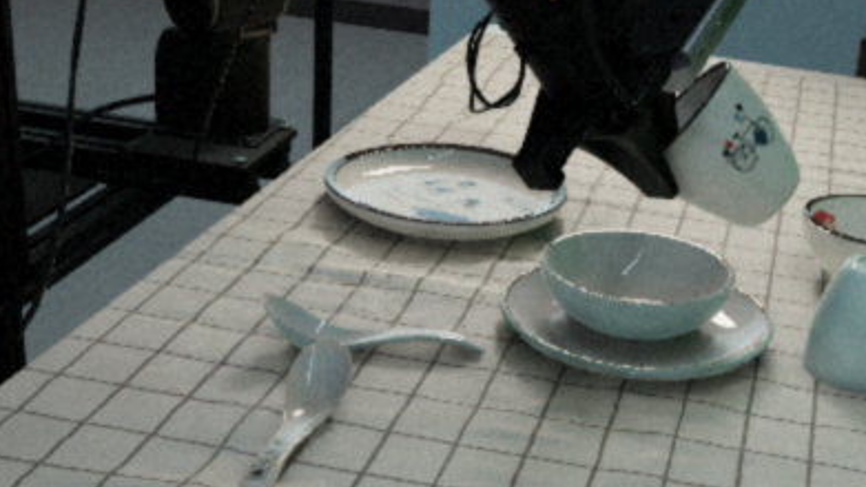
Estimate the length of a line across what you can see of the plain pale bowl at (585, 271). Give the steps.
True span ~ 12.1 cm
Edges: (544, 285), (734, 285)
Span in the image = 734 - 544 = 190 px
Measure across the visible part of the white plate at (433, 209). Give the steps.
True span ~ 18.5 cm
Edges: (327, 190), (566, 190)
Span in the image = 566 - 327 = 239 px
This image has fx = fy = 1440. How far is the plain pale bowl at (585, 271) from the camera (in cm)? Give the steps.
Depth = focal length * true span / span in the image = 1440 * 12.1 / 190 = 91.7 cm
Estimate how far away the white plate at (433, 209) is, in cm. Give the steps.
Depth = focal length * true span / span in the image = 1440 * 18.5 / 239 = 111.5 cm
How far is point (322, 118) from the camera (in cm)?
189.2
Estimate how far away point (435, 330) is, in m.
0.901
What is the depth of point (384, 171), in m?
1.172
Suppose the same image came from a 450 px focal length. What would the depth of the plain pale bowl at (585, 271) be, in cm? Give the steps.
Depth = focal length * true span / span in the image = 450 * 12.1 / 190 = 28.7 cm
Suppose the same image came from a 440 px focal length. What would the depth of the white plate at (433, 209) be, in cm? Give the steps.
Depth = focal length * true span / span in the image = 440 * 18.5 / 239 = 34.1 cm
